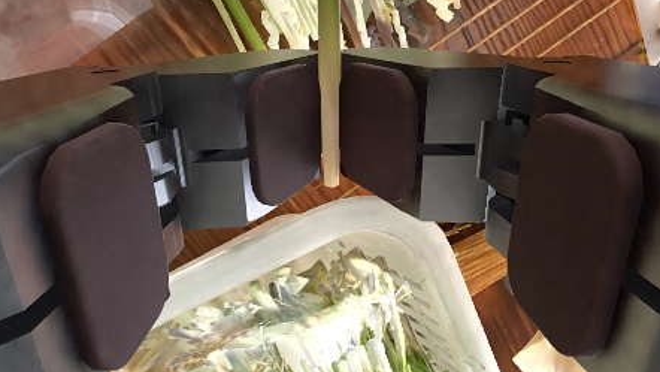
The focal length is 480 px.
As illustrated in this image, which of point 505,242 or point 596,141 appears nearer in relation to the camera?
point 596,141

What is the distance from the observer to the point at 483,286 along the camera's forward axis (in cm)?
34.4

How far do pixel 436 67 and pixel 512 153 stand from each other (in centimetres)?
2.2

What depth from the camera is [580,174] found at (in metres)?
0.057

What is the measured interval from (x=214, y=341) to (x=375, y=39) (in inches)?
7.43

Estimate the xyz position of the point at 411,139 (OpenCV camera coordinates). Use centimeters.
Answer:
(1.7, -1.0, 10.2)

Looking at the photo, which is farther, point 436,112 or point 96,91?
point 436,112

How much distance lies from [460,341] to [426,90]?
0.163m

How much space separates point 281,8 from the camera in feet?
0.747

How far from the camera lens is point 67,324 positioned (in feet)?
0.178

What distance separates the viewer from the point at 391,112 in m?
0.105

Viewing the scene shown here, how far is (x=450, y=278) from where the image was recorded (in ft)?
0.693

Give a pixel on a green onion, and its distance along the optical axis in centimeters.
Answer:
(326,26), 11.9 centimeters

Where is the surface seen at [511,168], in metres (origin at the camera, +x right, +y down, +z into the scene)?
(0.035, -0.003, 0.094)

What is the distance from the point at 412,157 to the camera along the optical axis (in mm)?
103

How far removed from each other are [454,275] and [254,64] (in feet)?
0.472

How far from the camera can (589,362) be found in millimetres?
61

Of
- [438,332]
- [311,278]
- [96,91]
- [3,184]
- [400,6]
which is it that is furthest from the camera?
[400,6]
